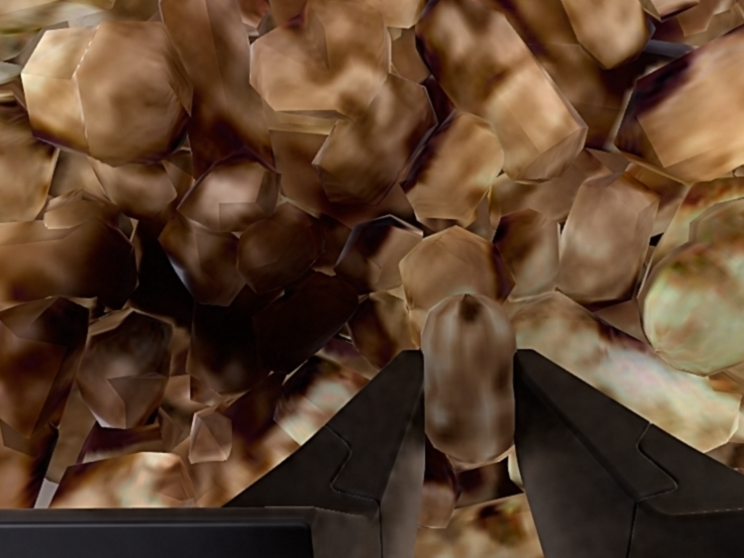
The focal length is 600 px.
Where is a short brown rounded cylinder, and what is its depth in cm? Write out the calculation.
Location: (476, 374)
Edge pixels: (469, 293), (469, 463)
Size in pixels = 463 − 293 = 170 px
Physical size ≈ 3.0 cm
Depth = focal length × physical size / size in pixels = 600 × 3.0 / 170 = 10.6 cm
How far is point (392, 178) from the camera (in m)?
0.14
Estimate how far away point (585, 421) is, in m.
0.08
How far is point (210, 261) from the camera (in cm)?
12.8
